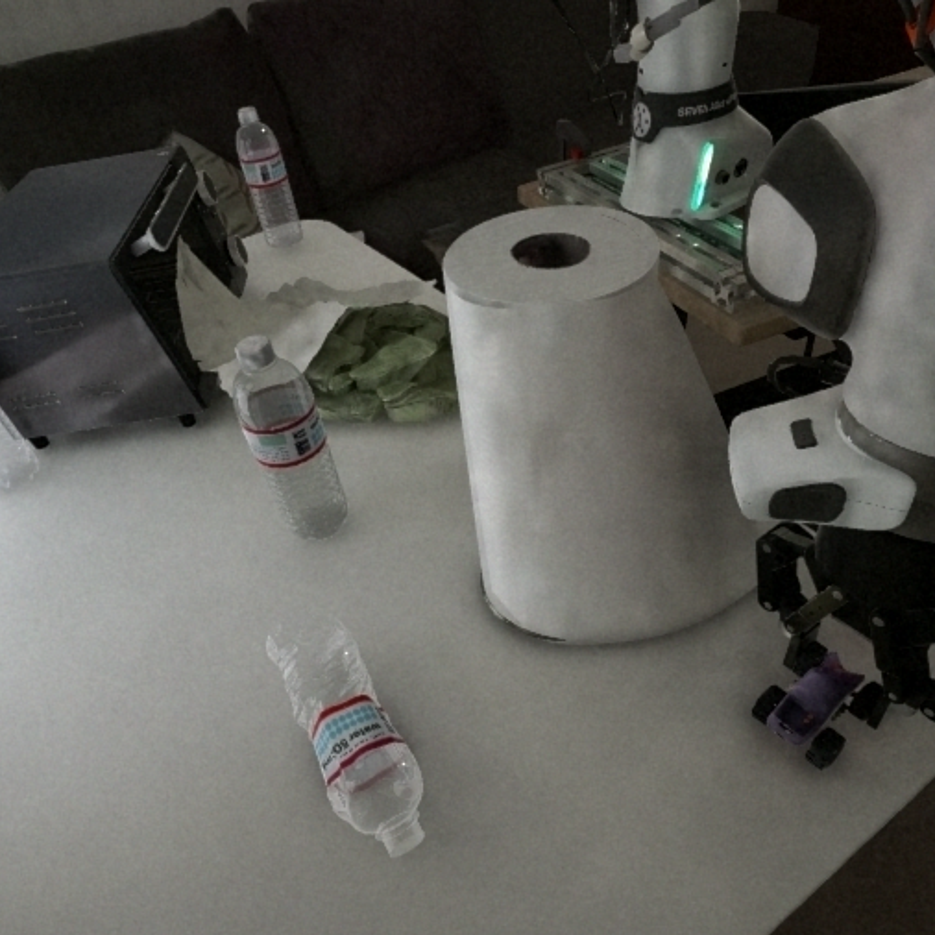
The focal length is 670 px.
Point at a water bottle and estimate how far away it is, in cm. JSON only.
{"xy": [318, 656], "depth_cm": 47.5}
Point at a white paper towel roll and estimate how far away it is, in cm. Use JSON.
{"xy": [603, 444], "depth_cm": 37.9}
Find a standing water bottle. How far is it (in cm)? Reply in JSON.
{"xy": [265, 420], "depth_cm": 52.3}
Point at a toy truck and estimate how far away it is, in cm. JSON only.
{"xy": [810, 701], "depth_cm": 41.1}
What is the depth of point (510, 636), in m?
0.534
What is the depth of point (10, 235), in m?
0.715
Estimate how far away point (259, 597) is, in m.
0.594
